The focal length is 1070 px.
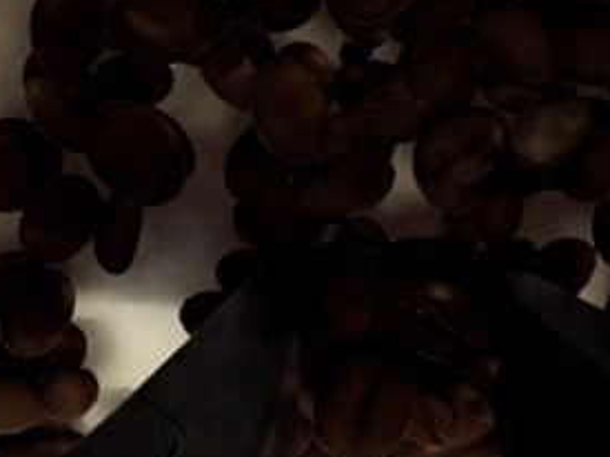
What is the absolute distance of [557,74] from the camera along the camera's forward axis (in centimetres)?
10.6

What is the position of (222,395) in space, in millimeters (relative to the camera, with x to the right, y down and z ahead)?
(-6, 12, 77)

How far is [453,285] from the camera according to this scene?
0.360 feet

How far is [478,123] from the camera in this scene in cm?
10.5

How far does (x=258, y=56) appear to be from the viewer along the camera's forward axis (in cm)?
10.6

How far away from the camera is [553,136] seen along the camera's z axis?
10.6cm

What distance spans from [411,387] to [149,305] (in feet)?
0.099

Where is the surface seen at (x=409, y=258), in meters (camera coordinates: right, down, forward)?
(0.010, 0.003, 0.109)

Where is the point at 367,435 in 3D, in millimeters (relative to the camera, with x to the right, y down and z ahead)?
(6, 20, 106)

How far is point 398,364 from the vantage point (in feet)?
0.341

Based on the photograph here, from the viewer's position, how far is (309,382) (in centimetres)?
11.0

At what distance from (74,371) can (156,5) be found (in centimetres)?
3.9

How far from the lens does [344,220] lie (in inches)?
4.41

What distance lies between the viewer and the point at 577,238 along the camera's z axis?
11.2 centimetres
